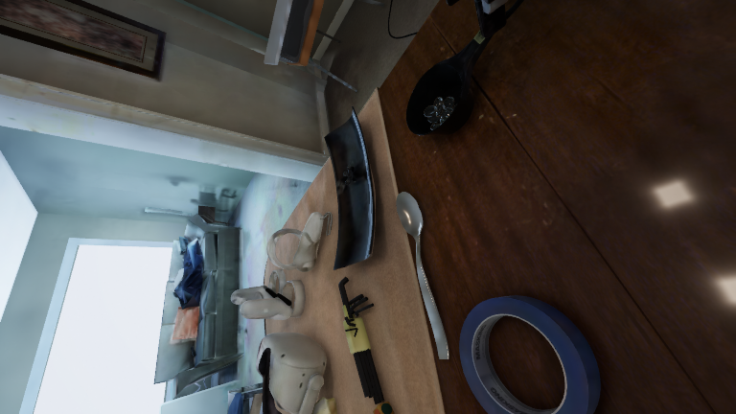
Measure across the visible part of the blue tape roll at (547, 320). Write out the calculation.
True size ≈ 10.8 cm
Edge pixels: (460, 354), (593, 354)
Apparent size = 593 − 460 = 133 px
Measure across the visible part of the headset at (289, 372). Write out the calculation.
True size ≈ 14.7 cm
Edge pixels: (285, 411), (294, 332)
Apparent size = √((294 − 285)² + (411 − 332)²) = 80 px
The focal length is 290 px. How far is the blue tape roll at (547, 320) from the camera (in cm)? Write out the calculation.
Depth = focal length × true size ÷ apparent size = 290 × 10.8 ÷ 133 = 23.5 cm
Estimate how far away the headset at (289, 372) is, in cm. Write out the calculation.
Depth = focal length × true size ÷ apparent size = 290 × 14.7 ÷ 80 = 53.3 cm
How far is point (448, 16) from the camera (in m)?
0.39
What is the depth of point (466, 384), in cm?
30.4
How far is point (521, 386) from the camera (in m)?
0.26
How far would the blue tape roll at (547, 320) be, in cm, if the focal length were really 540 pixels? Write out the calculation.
Depth = focal length × true size ÷ apparent size = 540 × 10.8 ÷ 133 = 43.8 cm
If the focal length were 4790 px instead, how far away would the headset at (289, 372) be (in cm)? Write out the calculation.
Depth = focal length × true size ÷ apparent size = 4790 × 14.7 ÷ 80 = 880.2 cm
